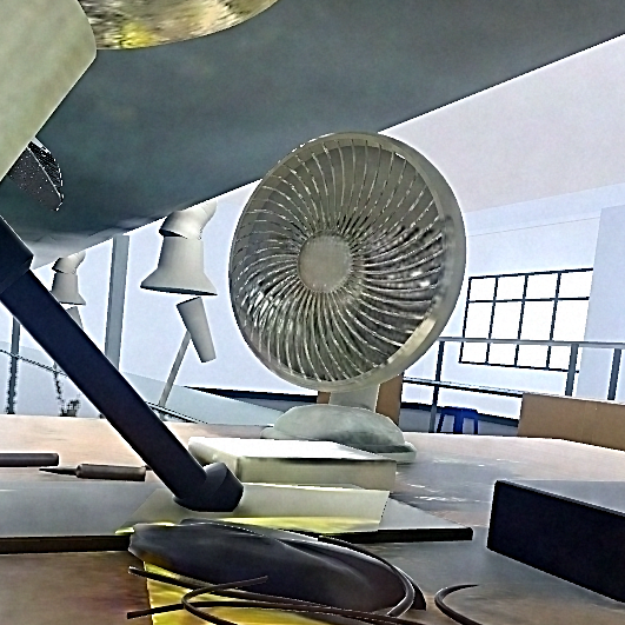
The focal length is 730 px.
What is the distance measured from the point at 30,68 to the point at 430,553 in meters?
0.192

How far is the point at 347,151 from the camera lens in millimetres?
505

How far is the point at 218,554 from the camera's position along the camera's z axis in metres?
0.185

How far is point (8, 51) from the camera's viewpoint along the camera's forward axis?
19.9 cm

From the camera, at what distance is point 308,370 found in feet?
1.653

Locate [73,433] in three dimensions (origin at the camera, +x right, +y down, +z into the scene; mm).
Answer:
(-147, 75, 431)

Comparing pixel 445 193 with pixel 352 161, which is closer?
pixel 445 193

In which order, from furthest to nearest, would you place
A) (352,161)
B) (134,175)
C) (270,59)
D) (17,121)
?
(134,175), (270,59), (352,161), (17,121)

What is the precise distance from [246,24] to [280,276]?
1.043ft

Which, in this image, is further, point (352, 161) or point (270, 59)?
point (270, 59)

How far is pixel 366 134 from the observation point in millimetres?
484

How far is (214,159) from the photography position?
3.931 ft

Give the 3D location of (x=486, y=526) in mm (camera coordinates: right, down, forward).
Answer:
(70, 87, 296)

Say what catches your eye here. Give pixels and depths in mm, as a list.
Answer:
- desk fan (316, 271): 486 mm

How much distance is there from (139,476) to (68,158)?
3.490ft

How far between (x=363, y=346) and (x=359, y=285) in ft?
0.133

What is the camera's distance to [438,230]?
18.34 inches

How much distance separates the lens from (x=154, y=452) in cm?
23.8
